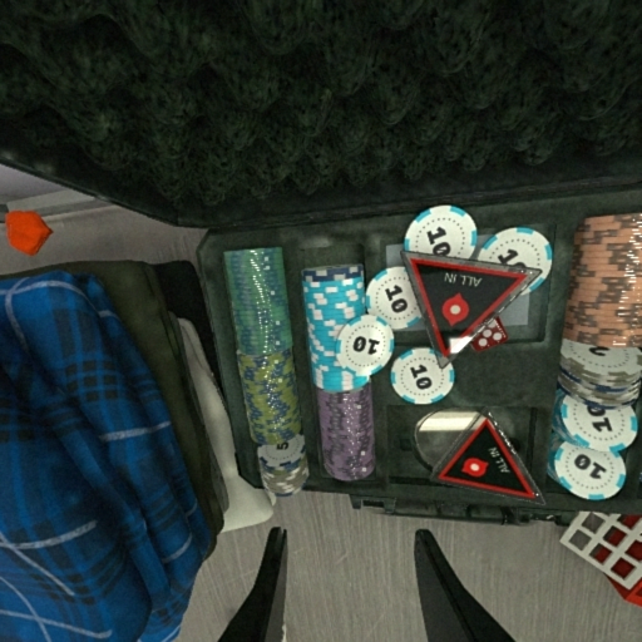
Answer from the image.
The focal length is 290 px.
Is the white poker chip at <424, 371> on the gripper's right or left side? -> right
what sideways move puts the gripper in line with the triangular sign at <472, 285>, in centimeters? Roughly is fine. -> Close to 7 centimeters to the right.
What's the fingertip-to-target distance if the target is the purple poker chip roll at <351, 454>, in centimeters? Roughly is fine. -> About 8 centimeters straight-line.
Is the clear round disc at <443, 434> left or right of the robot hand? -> That's right.
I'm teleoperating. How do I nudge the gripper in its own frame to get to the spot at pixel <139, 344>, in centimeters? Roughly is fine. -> You'd move 13 centimeters to the left, 8 centimeters up and 7 centimeters forward.
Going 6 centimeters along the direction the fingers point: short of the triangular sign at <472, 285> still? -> Nope.
